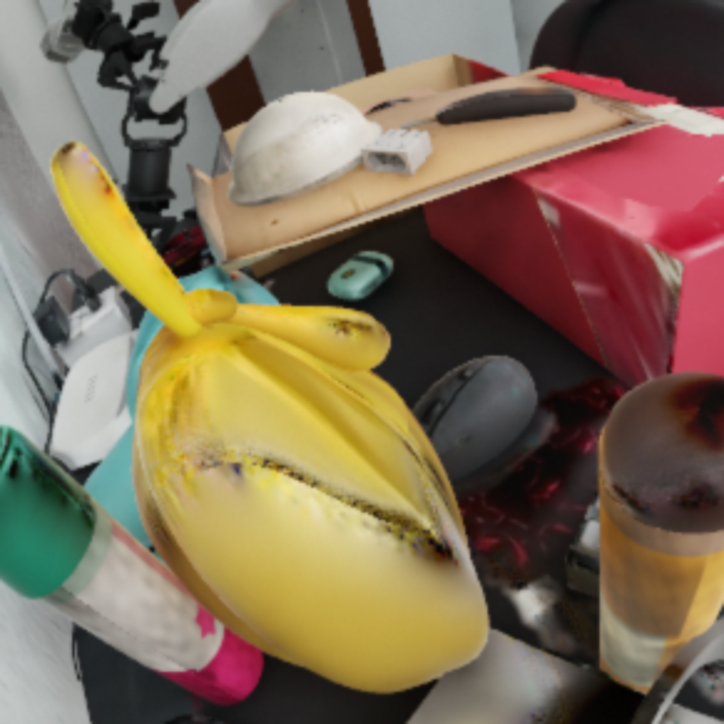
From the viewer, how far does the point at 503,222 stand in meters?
0.416

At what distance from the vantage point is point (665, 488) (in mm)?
103

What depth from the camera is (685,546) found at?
10.8 centimetres

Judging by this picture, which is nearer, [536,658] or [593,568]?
[536,658]

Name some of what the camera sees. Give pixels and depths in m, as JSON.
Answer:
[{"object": "green capped spray can", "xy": [212, 663], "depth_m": 0.267}, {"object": "open cardboard box", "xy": [269, 245], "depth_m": 0.402}, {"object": "orange cylindrical container", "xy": [645, 580], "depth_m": 0.127}, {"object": "yellow plastic bag", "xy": [369, 541], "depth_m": 0.182}]

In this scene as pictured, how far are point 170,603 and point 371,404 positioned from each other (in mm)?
135

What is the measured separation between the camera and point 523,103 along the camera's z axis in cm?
43.0

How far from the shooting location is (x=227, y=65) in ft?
2.124

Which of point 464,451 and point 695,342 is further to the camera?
point 464,451

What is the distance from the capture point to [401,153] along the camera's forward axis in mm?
394

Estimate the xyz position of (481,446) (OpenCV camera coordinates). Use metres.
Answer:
(0.074, 0.052, 0.346)

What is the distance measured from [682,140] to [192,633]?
0.455 meters

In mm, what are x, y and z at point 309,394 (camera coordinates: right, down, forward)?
(-19, 11, 206)

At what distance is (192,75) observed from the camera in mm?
635

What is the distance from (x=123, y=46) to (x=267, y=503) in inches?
37.78

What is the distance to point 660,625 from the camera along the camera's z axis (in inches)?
5.53

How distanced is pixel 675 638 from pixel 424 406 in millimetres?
230

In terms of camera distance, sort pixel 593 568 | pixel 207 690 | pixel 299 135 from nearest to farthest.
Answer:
1. pixel 593 568
2. pixel 207 690
3. pixel 299 135
